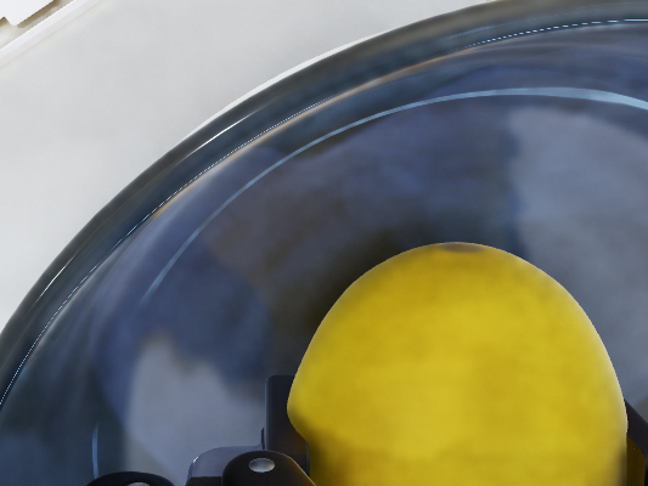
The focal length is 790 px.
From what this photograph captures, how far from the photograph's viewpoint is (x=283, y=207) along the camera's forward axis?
0.153 metres

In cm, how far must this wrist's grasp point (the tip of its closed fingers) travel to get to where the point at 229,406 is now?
4.4

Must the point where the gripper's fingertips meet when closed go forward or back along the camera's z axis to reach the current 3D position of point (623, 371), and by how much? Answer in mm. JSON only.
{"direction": "forward", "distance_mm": 19}

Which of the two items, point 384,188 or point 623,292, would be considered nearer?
point 384,188

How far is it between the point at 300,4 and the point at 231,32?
15 mm

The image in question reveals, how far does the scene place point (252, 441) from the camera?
18.1cm

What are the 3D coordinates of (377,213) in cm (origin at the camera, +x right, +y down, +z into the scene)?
(1.1, -0.6, 16.1)

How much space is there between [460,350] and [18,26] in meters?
0.249

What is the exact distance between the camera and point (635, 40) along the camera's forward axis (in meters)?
0.115

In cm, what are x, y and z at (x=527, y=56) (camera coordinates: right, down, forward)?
(3.3, -3.1, 13.0)

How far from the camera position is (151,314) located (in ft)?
0.502

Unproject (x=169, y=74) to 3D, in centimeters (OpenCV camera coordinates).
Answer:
(-3.0, -3.3, 15.5)

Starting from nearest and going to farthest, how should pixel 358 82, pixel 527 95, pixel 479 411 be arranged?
pixel 358 82, pixel 479 411, pixel 527 95

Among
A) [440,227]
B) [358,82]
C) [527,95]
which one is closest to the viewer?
[358,82]

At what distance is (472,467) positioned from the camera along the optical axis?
12.0cm

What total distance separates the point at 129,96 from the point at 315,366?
0.214ft

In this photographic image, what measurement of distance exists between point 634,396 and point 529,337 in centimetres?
8.3

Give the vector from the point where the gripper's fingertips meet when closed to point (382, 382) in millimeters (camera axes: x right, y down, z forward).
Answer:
(-13, -13, -46)

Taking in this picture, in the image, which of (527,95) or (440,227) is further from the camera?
(440,227)

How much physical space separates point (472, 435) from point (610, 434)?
2.6 centimetres

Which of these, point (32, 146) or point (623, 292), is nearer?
point (32, 146)

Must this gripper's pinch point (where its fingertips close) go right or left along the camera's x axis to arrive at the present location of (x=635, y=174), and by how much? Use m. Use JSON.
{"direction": "right", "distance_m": 0.040}

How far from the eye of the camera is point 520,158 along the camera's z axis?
0.521ft

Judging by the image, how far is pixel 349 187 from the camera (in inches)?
6.11

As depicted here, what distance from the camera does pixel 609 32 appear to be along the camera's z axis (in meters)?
0.107

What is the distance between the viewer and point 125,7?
0.148 metres

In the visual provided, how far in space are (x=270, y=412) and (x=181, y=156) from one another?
0.218ft
